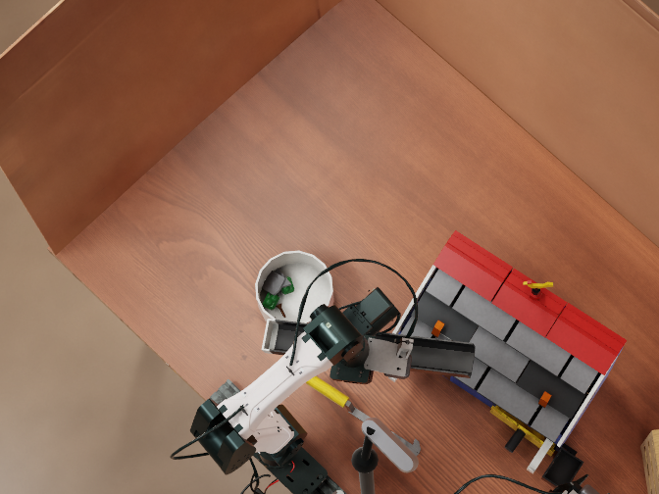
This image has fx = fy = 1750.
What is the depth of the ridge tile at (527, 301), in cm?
303.5
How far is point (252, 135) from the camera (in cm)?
337.8
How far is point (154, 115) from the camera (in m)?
3.19
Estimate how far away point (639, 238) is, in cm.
333.8
